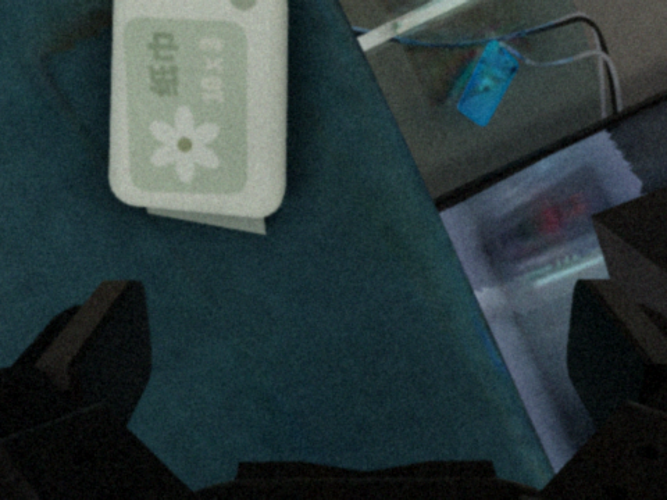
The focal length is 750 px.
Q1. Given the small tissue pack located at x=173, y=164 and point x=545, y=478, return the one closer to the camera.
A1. the small tissue pack located at x=173, y=164

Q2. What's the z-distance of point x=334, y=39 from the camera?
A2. 25.6 centimetres

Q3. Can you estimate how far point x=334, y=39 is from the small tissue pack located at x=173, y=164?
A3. 6.9 centimetres

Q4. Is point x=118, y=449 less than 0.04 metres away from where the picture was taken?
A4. no

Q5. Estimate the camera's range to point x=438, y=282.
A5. 28.2 centimetres

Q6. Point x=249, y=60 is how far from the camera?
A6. 23.7 centimetres

